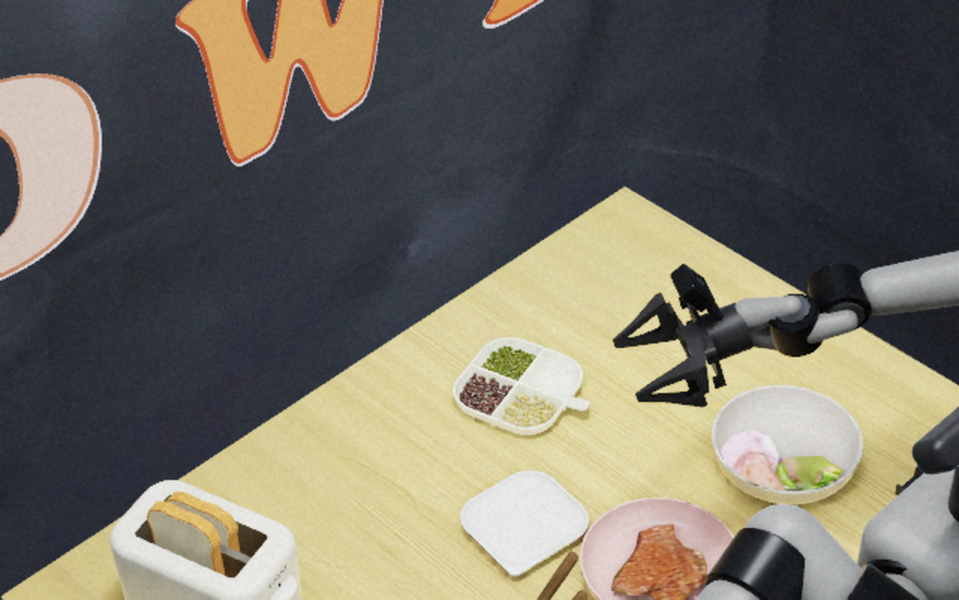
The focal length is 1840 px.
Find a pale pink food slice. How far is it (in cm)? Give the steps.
Position in the image: (734, 456)
Edge pixels: (720, 452), (776, 450)
Apparent span = √((776 − 720)² + (452 − 450)²) = 56 px
Physical span ≈ 7.4 cm
Depth = focal length × physical span / apparent span = 1840 × 7.4 / 56 = 243.1 cm
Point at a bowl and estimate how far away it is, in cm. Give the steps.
Position in the image: (802, 413)
Edge pixels: (712, 444), (862, 444)
Apparent span = 862 − 712 = 150 px
Physical span ≈ 19.6 cm
Depth = focal length × physical span / apparent span = 1840 × 19.6 / 150 = 240.4 cm
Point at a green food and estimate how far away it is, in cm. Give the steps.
Position in the image: (811, 476)
Edge pixels: (775, 473), (840, 473)
Apparent span = 840 − 775 = 65 px
Physical span ≈ 8.5 cm
Depth = focal length × physical span / apparent span = 1840 × 8.5 / 65 = 240.6 cm
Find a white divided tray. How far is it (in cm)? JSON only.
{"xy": [553, 381], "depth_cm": 255.4}
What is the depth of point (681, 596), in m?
2.25
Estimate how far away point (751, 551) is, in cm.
170.5
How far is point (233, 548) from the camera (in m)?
2.17
